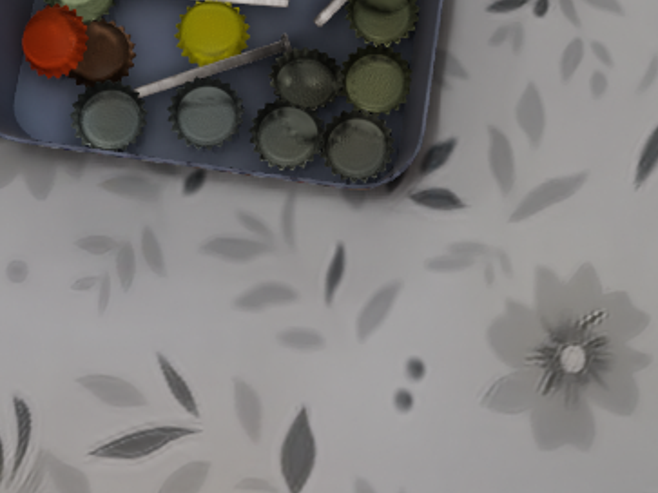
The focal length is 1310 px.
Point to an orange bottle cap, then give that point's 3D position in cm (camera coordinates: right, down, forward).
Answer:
(51,40), at (-11.6, -8.7, 56.2)

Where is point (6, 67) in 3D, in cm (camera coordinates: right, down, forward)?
(-13.4, -7.5, 56.1)

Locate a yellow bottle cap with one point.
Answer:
(200,37)

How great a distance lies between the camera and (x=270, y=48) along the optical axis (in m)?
0.564

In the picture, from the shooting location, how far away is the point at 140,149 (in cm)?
56.5

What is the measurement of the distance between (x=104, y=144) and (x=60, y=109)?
25mm

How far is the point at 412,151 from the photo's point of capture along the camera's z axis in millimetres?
527

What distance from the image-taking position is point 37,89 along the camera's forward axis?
0.571 metres

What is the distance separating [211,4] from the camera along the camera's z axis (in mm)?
570

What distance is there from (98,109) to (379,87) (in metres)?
0.120

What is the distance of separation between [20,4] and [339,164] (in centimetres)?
15.1

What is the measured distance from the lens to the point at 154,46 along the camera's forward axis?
573mm

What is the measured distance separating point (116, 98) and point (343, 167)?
0.101m

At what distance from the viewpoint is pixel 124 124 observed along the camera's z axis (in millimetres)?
566

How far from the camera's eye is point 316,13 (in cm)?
57.3

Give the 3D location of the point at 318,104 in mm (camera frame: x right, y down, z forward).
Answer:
(-5, -60, 558)
